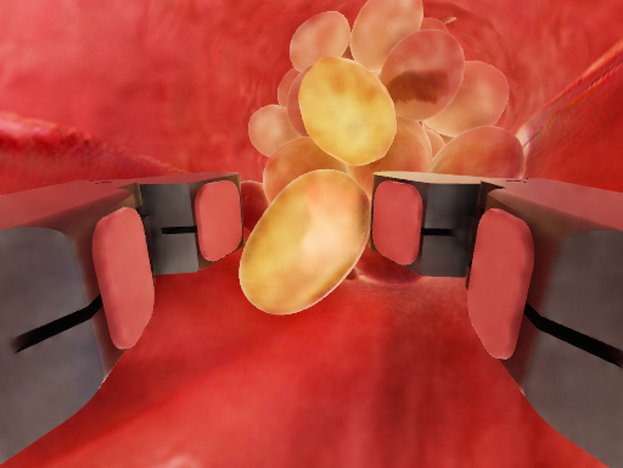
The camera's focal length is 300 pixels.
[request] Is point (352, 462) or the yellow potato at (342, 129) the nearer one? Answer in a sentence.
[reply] Of point (352, 462) and the yellow potato at (342, 129), the camera is closer to point (352, 462).
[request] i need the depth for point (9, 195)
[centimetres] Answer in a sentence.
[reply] From the lens, point (9, 195) is about 8.3 cm away.
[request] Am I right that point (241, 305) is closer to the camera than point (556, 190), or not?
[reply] nope
